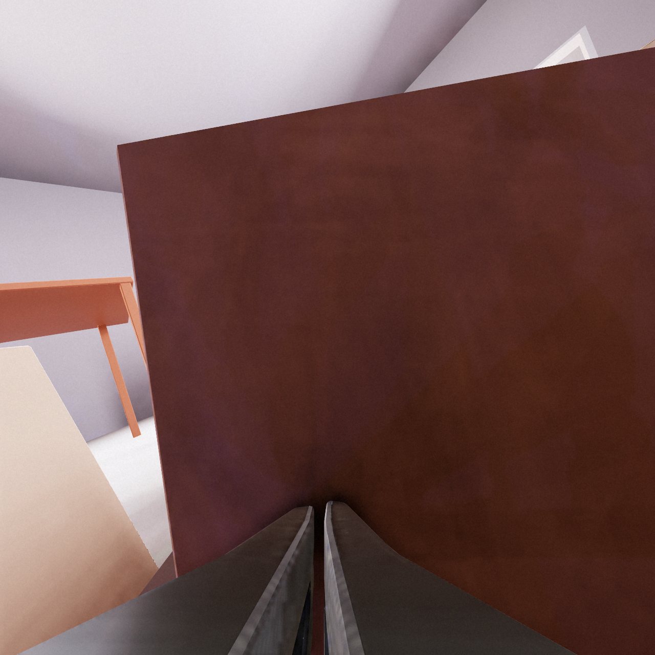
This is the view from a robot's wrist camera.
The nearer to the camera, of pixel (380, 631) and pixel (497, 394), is pixel (380, 631).
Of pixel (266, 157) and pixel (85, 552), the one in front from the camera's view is pixel (266, 157).
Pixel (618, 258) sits 63 millimetres from the camera.
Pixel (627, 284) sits 62 millimetres from the camera.
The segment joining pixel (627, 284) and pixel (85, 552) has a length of 384 millimetres.
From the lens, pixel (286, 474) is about 60 millimetres away.
